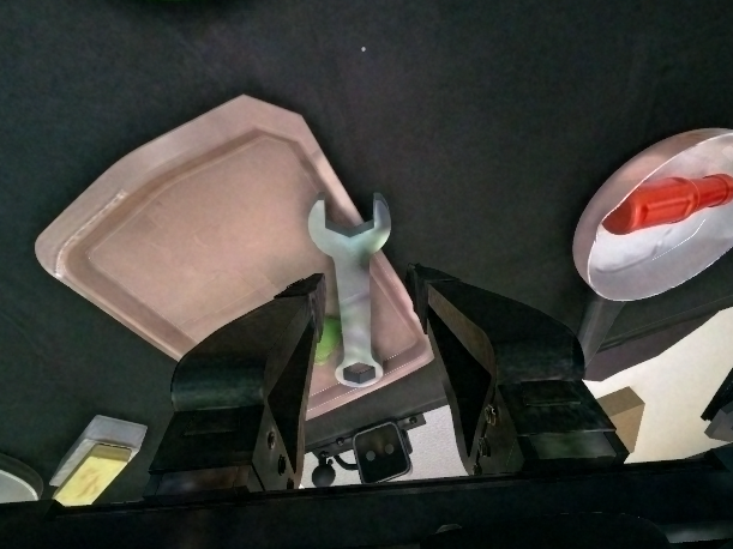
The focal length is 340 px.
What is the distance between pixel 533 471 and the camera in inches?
2.47

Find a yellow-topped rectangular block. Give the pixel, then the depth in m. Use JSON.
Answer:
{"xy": [76, 494], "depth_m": 0.252}

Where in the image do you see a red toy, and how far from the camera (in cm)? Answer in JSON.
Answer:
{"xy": [679, 205], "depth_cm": 19.7}

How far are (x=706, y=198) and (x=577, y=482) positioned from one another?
23.3 centimetres

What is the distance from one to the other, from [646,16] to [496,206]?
0.110 metres

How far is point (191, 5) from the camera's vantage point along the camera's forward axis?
0.438 feet

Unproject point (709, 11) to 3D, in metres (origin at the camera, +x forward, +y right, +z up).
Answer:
(0.170, 0.171, 0.131)

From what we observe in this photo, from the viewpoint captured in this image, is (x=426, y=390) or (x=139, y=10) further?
(x=426, y=390)

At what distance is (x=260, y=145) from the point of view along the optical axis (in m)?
0.163

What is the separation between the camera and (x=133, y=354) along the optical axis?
226 millimetres

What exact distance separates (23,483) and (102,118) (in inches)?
11.68

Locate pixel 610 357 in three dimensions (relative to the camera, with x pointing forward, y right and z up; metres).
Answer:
(0.720, 0.519, -0.178)

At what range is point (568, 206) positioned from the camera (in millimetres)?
223

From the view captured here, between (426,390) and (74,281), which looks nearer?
(74,281)

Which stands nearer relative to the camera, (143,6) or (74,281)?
(143,6)

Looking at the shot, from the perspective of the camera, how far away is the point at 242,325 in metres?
0.092

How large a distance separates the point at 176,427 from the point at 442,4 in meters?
0.183

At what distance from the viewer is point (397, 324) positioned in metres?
0.250

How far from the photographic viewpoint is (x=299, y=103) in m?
0.160
